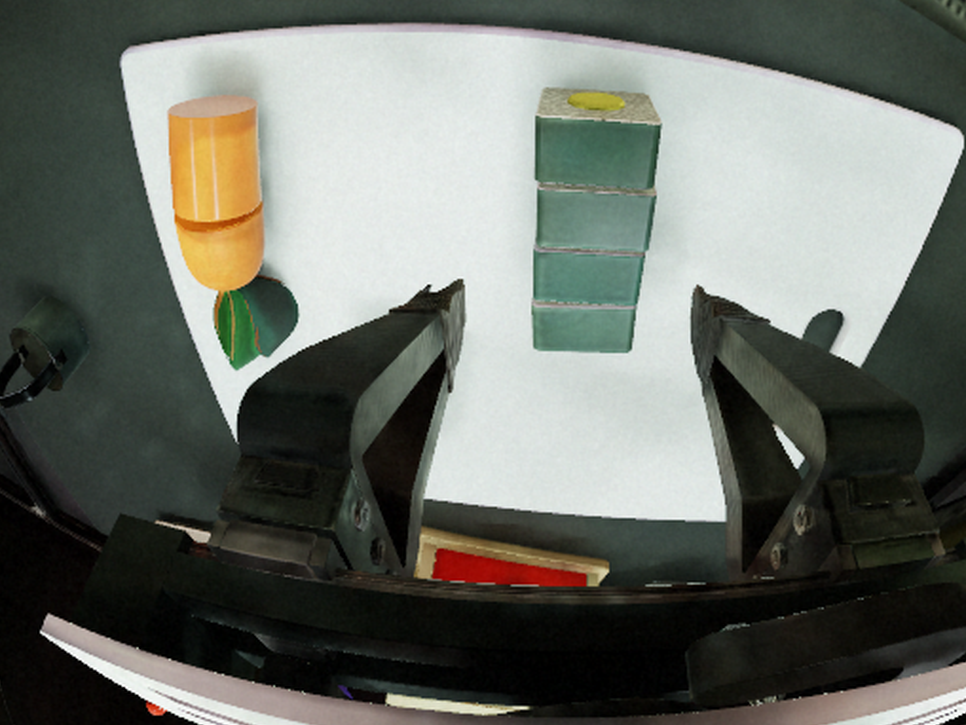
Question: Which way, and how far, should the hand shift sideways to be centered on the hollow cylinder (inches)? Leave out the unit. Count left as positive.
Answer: +12.7

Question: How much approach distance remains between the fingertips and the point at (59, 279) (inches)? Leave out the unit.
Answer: 3.3

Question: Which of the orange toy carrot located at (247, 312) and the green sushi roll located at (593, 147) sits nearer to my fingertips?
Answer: green sushi roll

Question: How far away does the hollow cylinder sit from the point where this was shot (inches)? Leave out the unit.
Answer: 9.6

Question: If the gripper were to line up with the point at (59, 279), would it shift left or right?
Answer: left

